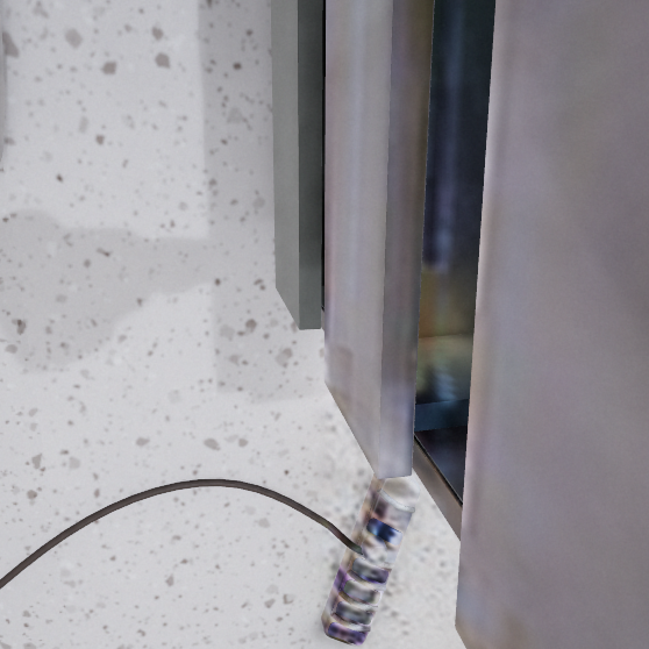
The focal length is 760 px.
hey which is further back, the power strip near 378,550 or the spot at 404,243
power strip near 378,550
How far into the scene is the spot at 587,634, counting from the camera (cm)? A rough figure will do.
20
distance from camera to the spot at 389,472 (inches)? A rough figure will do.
15
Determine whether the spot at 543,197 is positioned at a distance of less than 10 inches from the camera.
Yes.
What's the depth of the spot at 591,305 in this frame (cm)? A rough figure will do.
19
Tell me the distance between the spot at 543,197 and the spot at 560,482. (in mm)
79
